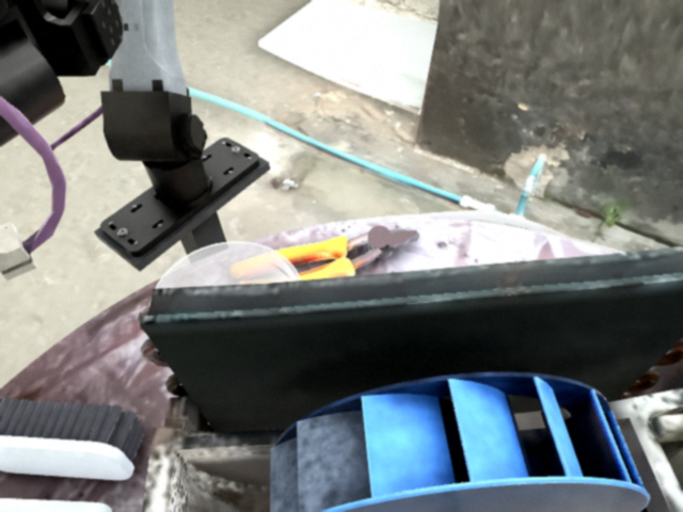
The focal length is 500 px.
Which would the camera see as farther away: the yellow handled pliers at (339, 248) or pixel (367, 414)?
[a] the yellow handled pliers at (339, 248)
[b] pixel (367, 414)

[a] the yellow handled pliers at (339, 248)

Tell me if the scrub brush at (62, 450) is nearer to the camera than 700 mm.
[a] No
[b] Yes

[b] Yes

how far between the scrub brush at (62, 450) and the yellow handled pliers at (339, 248)
[a] 309 mm
[b] 1483 mm
[c] 141 mm
[d] 677 mm

[a] 309 mm

Need depth of pixel (195, 118) from the camera.
[a] 61 mm
[b] 511 mm
[c] 123 mm
[d] 251 mm

[b] 511 mm

distance from camera to pixel (524, 501)?
[a] 101 mm
[b] 409 mm
[c] 203 mm
[d] 824 mm

[c] 203 mm

How far back from the lens is pixel (348, 425)?
[a] 78 mm
[b] 219 mm
[c] 131 mm

[b] 219 mm

Pixel (132, 398): more than 200 mm from the lens or not?
[a] Yes
[b] No

[a] Yes

Estimate the distance between the camera and pixel (562, 490).
[a] 283 mm
[b] 130 mm
[c] 192 mm
[d] 88 mm

[c] 192 mm

